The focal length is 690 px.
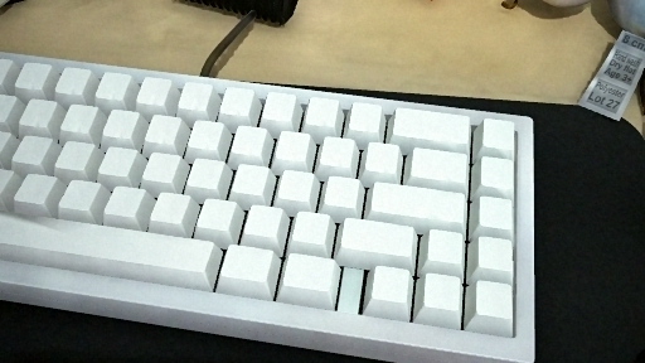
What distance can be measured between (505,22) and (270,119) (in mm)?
194

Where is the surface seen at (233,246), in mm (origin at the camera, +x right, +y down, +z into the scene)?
(-35, 25, 269)

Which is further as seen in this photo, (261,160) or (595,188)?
(595,188)

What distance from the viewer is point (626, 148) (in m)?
0.349

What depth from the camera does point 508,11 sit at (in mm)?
429

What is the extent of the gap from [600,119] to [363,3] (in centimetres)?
16.0

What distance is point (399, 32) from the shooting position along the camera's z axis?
1.357 ft

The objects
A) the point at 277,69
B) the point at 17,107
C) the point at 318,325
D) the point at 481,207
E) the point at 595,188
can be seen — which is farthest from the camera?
the point at 277,69

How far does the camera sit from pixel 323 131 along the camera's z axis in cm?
30.1

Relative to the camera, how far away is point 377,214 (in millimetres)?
278

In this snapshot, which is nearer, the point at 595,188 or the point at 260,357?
the point at 260,357

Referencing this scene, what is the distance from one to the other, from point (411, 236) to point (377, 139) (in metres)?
0.050

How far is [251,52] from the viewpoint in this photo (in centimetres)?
39.8

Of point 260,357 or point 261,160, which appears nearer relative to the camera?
point 260,357

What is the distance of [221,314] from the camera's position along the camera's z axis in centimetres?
26.0

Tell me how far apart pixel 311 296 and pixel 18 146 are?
0.490 feet

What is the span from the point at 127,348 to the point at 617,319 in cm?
19.9

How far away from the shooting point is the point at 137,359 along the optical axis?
268 millimetres

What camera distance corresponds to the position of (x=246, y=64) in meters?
0.391

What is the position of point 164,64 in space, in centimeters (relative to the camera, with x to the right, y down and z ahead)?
(-8.9, -6.6, 38.9)

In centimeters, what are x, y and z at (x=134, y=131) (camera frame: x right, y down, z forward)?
(-8.2, -2.2, 30.0)

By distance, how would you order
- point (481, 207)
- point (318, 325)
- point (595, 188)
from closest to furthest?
point (318, 325) < point (481, 207) < point (595, 188)

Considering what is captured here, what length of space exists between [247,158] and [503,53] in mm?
186
